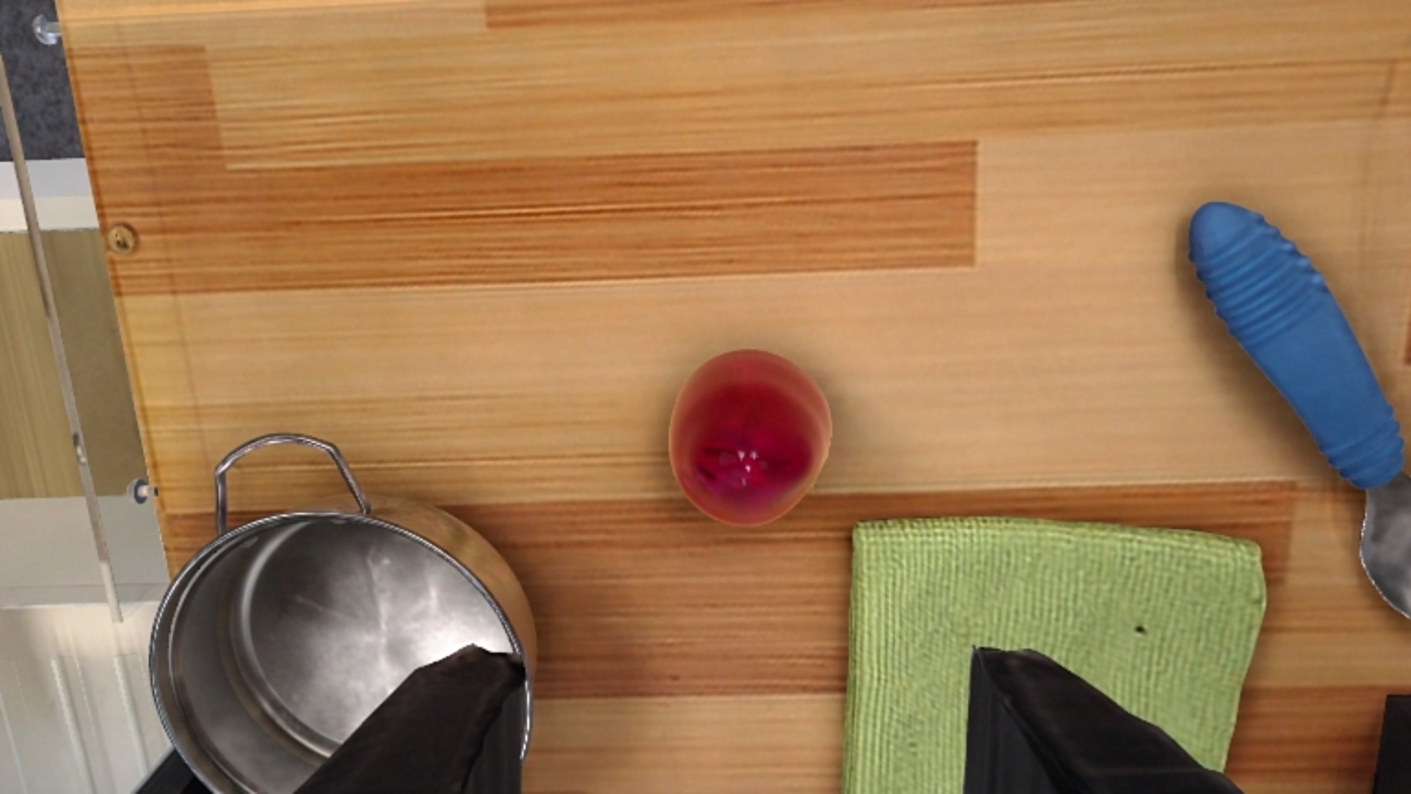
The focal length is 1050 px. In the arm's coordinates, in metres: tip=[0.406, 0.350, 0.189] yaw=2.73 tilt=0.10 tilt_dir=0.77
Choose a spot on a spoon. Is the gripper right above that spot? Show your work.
Spoon: at (1307, 317)
Going straight down, the gripper lands at: (746, 427)
Error right in the image ≈ 0.131 m
Error up in the image ≈ 0.021 m
Image right, in the arm's axes = (cos(yaw), sin(yaw)) = (cos(2.73), sin(2.73)) = (-0.916, 0.400)
Image up, in the arm's axes = (-sin(yaw), cos(yaw)) = (-0.400, -0.916)
Move = error right · image right + error up · image up = 0.131 · (-0.916, 0.400) + 0.021 · (-0.400, -0.916) = (-0.128, 0.033) m
Goal = tip + move = (0.406, 0.350) + (-0.128, 0.033) = (0.278, 0.383) m
Distance to move = √((-0.128)² + 0.033²) = 0.132 m
Lined up (within 0.02 m)? 0.132 ≥ 0.02, so no
